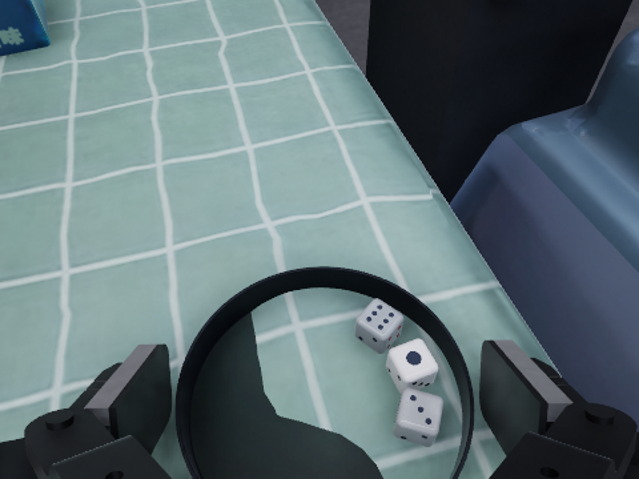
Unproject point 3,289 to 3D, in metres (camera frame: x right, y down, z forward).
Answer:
(-0.115, 0.018, 0.188)

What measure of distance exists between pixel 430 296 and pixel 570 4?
29.0cm

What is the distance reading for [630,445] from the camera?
0.090m

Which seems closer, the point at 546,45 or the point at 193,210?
the point at 193,210

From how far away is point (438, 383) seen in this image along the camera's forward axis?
0.158 m

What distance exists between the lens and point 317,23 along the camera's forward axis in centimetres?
29.8

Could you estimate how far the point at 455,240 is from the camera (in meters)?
0.196

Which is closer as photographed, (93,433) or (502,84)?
(93,433)

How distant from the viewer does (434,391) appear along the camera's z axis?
6.14 inches

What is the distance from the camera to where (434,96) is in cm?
40.5

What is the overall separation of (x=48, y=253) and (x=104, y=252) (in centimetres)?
2.2

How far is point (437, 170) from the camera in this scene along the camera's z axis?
445 millimetres

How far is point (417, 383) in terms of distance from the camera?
153 millimetres

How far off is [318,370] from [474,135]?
0.320 meters

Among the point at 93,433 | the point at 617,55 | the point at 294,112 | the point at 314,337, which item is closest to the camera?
the point at 93,433

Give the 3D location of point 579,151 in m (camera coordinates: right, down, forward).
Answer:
(0.162, -0.055, 0.329)

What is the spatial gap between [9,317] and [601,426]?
18.0 cm
